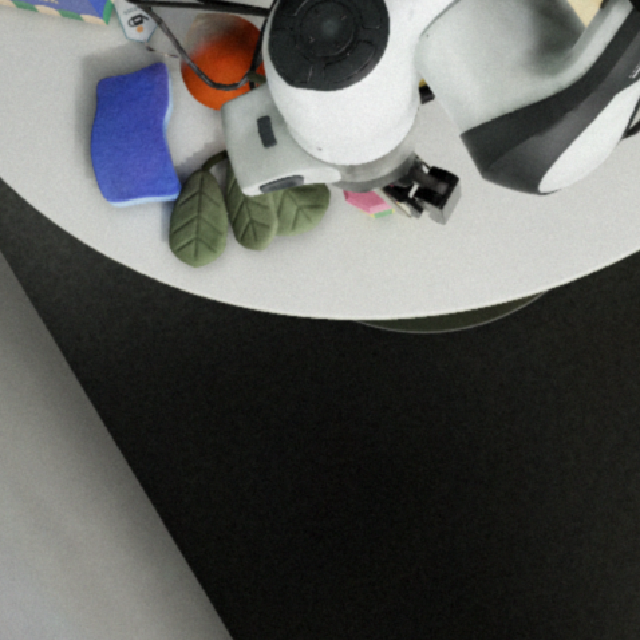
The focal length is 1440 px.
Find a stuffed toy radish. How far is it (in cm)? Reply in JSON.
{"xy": [194, 228], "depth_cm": 118.2}
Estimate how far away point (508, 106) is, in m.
0.811
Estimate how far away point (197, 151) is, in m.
1.210
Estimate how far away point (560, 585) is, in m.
2.107
